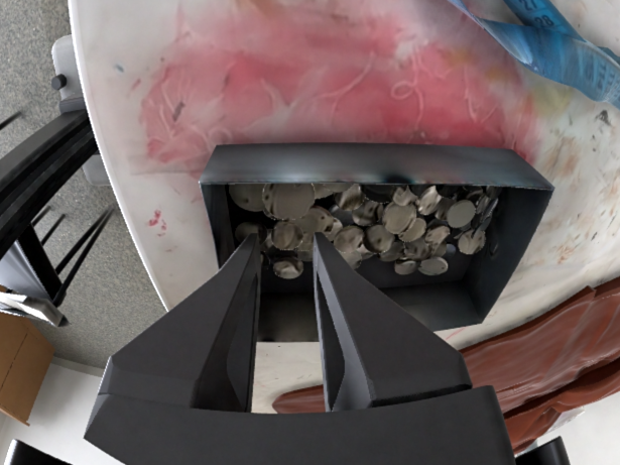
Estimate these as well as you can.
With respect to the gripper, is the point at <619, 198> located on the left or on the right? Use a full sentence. The lateral correction needed for the point at <619, 198> is to the right.
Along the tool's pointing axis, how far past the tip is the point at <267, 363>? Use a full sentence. In the pointing direction, the distance still to close between the jaws and the point at <267, 363> is 1.4 cm.
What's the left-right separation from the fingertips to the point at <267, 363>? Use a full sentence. The lateral offset of the point at <267, 363> from the gripper fingertips is 1.1 cm to the left.
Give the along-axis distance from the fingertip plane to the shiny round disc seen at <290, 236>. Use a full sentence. The approach depth from the fingertips to the shiny round disc seen at <290, 236> is about 0.6 cm.
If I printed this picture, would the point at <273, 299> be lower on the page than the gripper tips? Yes.
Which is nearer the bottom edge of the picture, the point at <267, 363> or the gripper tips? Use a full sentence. The point at <267, 363> is closer to the bottom edge than the gripper tips.
